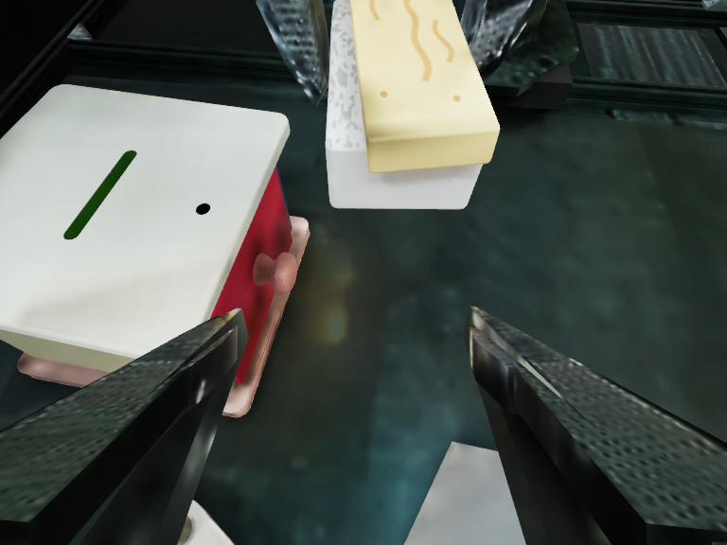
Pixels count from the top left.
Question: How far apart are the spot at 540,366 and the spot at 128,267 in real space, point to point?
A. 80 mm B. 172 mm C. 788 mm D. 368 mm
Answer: B

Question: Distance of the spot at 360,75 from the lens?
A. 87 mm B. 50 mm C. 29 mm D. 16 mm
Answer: A

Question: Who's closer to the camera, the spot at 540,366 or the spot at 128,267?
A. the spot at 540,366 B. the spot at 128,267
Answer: A

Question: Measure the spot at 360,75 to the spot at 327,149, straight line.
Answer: 17 mm

